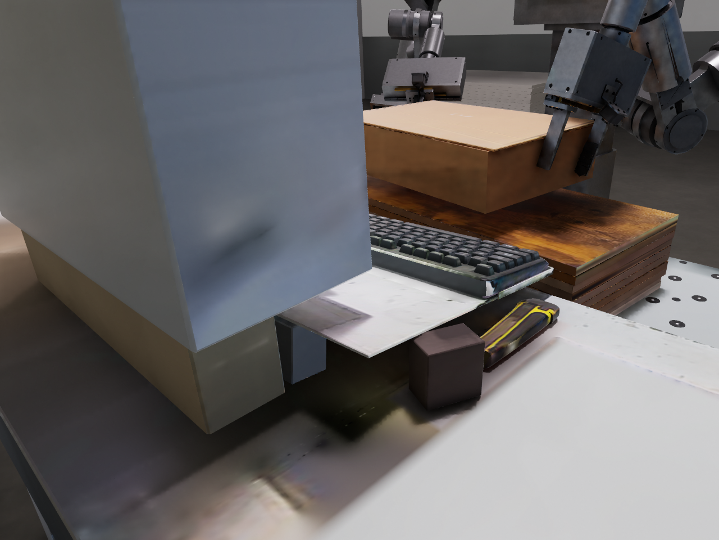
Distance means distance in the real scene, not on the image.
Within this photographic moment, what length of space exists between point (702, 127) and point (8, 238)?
1.131 meters

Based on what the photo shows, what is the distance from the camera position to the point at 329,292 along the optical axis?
514 millimetres

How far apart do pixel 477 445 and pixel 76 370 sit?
0.367 m

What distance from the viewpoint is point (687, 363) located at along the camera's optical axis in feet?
1.573

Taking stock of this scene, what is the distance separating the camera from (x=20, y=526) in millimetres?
1667

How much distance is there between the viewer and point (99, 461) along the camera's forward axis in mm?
390

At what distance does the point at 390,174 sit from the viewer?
2.826 ft

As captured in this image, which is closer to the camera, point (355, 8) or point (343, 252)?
point (355, 8)

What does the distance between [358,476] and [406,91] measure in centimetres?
90.3

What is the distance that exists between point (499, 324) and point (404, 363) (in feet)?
0.339

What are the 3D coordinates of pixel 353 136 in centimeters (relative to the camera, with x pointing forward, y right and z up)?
(39.9, -0.5, 9.9)

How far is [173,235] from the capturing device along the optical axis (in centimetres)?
31.9

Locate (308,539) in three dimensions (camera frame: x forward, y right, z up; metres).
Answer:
(0.325, -0.031, -0.163)

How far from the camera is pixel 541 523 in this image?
0.330m

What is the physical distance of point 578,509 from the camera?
1.109 ft

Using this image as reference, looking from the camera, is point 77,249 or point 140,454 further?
point 77,249

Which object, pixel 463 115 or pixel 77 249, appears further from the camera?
pixel 463 115
